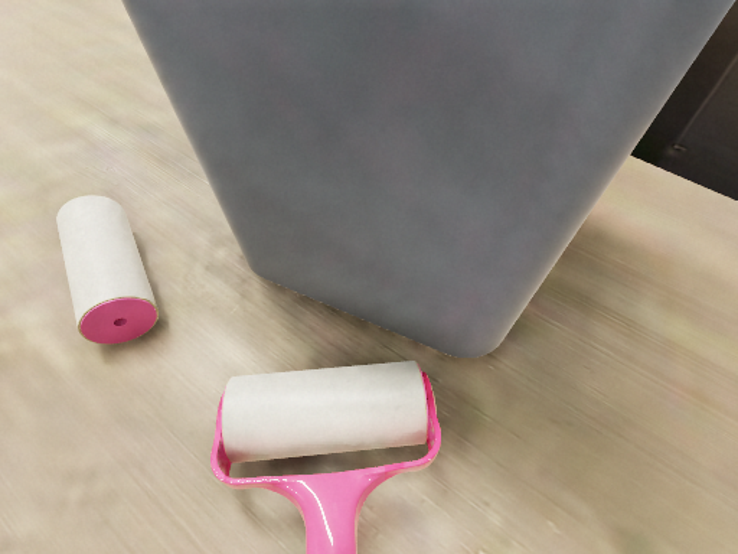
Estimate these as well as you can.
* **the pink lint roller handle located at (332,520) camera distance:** 17.9 cm
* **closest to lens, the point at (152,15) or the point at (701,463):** the point at (152,15)
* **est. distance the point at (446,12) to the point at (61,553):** 28.0 cm
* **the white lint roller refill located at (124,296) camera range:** 25.2 cm
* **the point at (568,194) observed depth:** 14.9 cm
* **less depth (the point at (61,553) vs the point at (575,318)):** the point at (61,553)
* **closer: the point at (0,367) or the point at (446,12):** the point at (446,12)
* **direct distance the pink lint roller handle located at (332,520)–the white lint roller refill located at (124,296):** 17.0 cm
